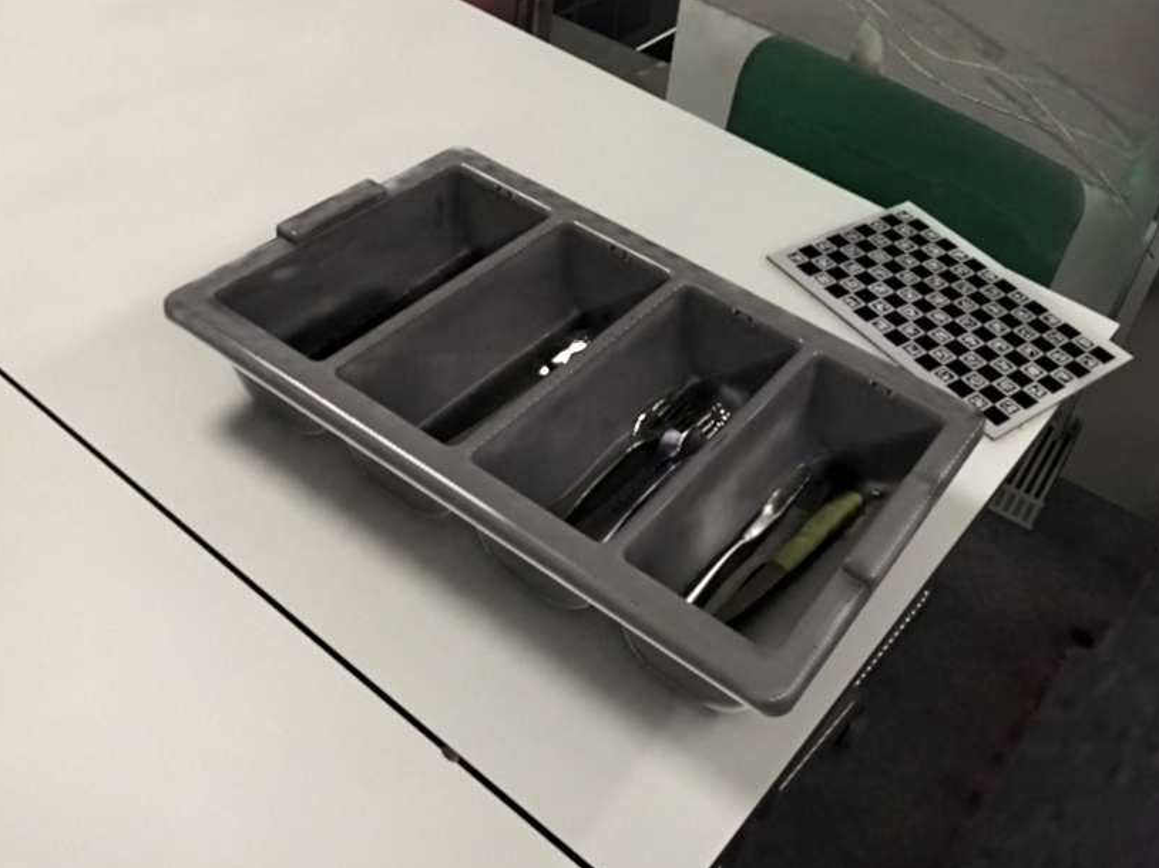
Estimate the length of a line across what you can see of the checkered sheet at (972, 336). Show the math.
Physical size ~ 29.2 cm
Opposite edges: (825, 233), (1063, 399)
Apparent size = sqrt((1063 - 825)**2 + (399 - 233)**2) = 290 px
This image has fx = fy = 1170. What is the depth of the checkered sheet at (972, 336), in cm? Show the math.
Depth = focal length * physical size / apparent size = 1170 * 29.2 / 290 = 117.8 cm
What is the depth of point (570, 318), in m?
1.03
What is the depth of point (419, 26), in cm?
144.8
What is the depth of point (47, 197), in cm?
107.3
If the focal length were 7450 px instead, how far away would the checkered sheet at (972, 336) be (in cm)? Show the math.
Depth = focal length * physical size / apparent size = 7450 * 29.2 / 290 = 750.1 cm
